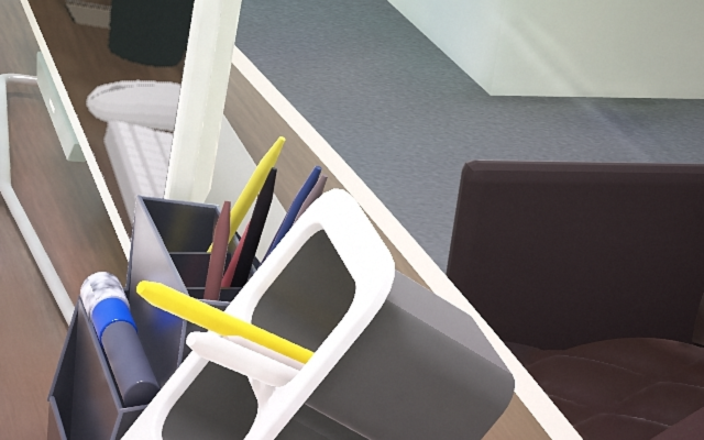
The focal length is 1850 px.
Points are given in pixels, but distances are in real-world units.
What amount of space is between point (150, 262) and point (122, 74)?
21.0 centimetres

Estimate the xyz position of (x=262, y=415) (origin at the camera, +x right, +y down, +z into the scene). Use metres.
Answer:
(-0.036, 0.078, 0.735)

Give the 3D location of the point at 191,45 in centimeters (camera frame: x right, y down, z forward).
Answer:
(-7.9, -8.6, 91.5)

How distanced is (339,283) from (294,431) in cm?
9.1

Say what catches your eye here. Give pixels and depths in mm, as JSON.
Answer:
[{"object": "white pen", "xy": [246, 364], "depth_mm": 727}, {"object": "black writing utensil", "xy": [260, 221], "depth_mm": 857}, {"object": "reddish-brown pencil", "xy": [218, 237], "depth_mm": 856}]

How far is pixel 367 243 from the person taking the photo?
2.449ft

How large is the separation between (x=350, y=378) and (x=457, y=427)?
5.4 cm

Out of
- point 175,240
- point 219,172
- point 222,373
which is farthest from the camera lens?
point 219,172

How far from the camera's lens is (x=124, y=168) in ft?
3.44

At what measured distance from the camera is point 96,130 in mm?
1138

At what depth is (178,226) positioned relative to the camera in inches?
36.93

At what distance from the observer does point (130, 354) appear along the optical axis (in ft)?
2.80

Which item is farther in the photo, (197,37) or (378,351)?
(197,37)

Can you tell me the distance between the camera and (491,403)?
30.02 inches

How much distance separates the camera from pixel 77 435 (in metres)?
0.94

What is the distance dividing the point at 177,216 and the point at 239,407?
0.14 metres

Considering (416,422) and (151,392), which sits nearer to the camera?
(416,422)

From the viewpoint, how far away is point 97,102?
114.1 centimetres
